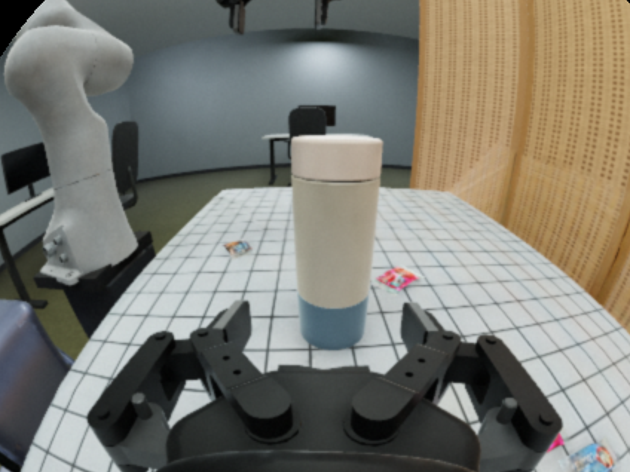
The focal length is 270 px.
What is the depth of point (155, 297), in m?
0.292
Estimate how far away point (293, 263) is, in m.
0.374
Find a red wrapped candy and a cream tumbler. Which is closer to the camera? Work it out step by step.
Red wrapped candy: at (387, 281), depth ≈ 32.8 cm
Cream tumbler: at (332, 247), depth ≈ 18.4 cm
Depths: 18.4 < 32.8
Answer: cream tumbler
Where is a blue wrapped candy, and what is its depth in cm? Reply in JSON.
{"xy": [571, 465], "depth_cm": 11.4}
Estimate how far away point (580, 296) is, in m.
0.311
